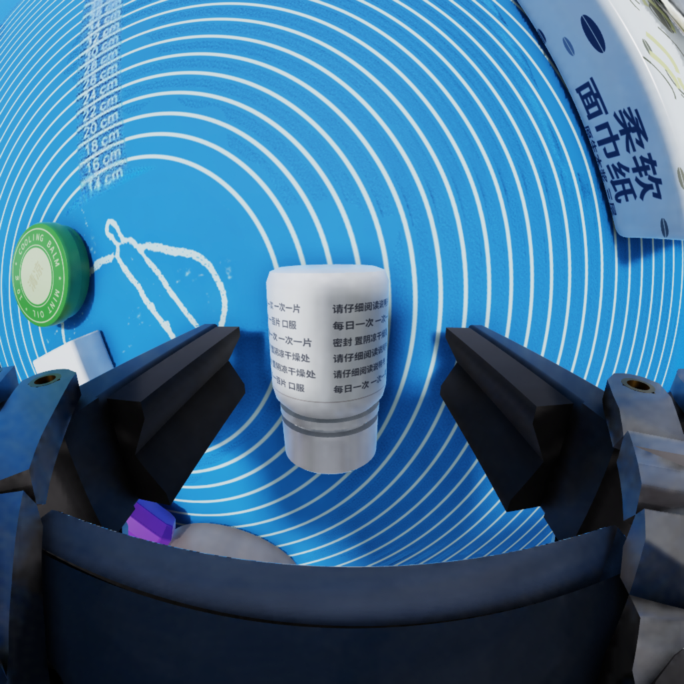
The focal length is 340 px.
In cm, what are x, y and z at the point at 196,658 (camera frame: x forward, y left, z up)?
(1.2, 0.8, -1.8)

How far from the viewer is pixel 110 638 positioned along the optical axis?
0.44 inches

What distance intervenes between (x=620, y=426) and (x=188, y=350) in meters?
0.082

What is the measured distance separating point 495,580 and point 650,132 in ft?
0.439

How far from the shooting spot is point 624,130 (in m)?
0.074

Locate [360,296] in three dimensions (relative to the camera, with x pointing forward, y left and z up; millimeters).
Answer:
(85, -5, 11)

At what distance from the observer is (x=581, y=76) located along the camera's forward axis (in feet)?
0.256

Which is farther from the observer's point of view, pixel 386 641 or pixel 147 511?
pixel 147 511

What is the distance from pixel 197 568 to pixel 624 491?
0.120ft

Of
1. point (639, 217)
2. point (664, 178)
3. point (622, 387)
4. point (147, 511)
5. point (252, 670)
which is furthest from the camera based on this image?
point (147, 511)

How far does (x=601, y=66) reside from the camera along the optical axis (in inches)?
2.58

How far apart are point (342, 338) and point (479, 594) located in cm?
7.1

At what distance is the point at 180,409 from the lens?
68 millimetres

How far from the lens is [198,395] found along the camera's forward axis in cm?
7.7

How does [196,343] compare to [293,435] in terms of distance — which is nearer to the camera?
[196,343]

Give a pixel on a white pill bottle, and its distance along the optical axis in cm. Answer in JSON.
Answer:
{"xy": [329, 385], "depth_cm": 8.9}

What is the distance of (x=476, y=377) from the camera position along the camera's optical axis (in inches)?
3.06

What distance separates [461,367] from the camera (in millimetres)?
94
